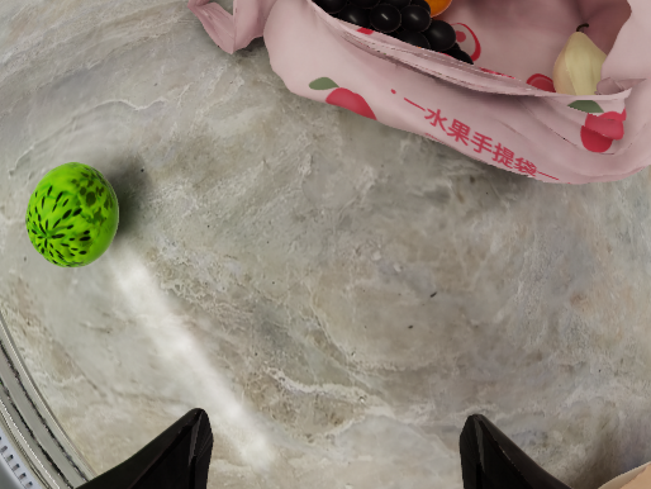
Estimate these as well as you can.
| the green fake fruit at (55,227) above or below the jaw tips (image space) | Above. |
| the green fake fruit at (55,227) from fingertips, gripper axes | Left: 15.8 centimetres, up: 4.5 centimetres, forward: 7.2 centimetres. |
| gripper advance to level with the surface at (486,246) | 14.9 centimetres. |
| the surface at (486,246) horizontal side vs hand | Right. |
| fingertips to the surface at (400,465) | Right: 4.6 centimetres, down: 14.2 centimetres, forward: 7.4 centimetres. |
